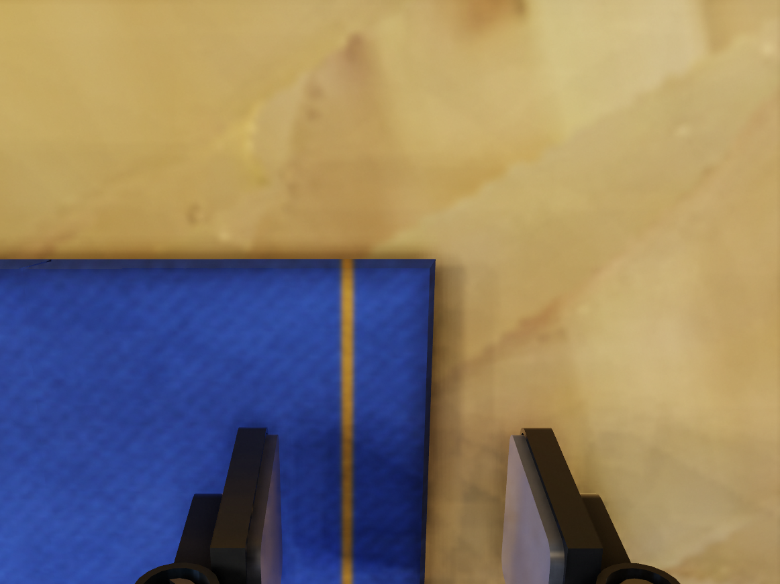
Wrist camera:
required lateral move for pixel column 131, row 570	left
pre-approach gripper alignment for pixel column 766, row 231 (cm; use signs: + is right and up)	(7.1, 4.6)
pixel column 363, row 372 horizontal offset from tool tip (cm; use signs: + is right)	-0.5
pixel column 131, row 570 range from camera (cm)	19.4
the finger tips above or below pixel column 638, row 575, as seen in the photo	above
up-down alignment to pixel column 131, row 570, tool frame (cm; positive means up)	-2.4
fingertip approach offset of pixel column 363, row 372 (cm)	0.9
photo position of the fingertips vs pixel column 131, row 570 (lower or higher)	higher
